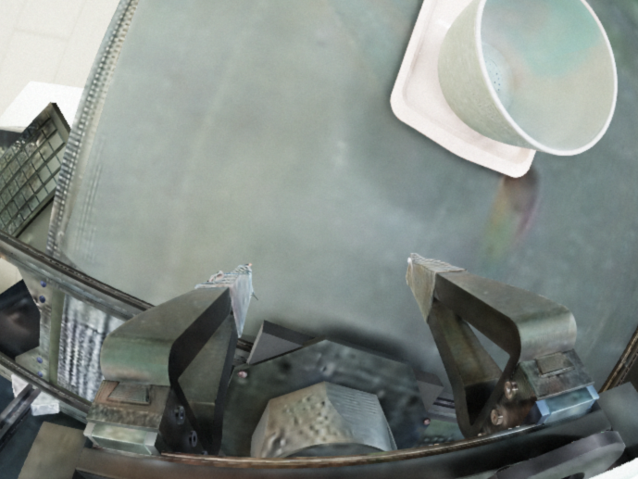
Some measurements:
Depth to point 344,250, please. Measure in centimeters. 30.5 cm
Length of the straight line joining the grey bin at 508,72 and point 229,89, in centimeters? 24.6 cm
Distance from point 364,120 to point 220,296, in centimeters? 21.5 cm
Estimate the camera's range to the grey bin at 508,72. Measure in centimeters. 26.8 cm
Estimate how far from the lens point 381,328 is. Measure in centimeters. 32.7 cm
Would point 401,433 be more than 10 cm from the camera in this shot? Yes
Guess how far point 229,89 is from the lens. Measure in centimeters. 26.5 cm
